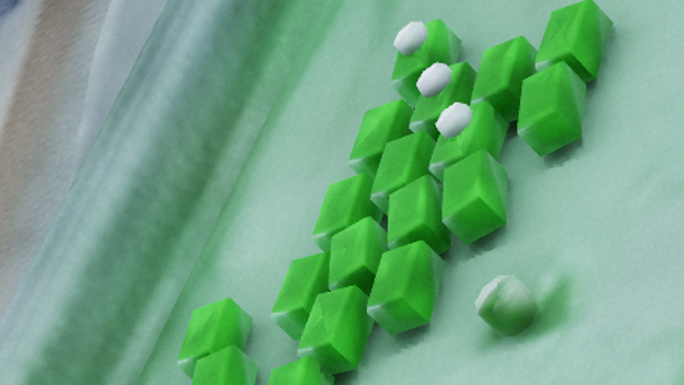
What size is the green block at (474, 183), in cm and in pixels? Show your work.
Real size ≈ 1.6 cm
Opposite edges: (473, 242), (476, 152)
Size in pixels = √((476 − 473)² + (242 − 152)²) = 90 px
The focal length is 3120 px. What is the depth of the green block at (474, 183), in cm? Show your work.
Depth = focal length × real size / size in pixels = 3120 × 1.6 / 90 = 55.5 cm
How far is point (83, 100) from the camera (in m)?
0.712
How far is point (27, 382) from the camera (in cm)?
60.7
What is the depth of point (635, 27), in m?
0.571
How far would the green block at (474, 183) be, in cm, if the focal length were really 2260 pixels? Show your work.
Depth = focal length × real size / size in pixels = 2260 × 1.6 / 90 = 40.2 cm
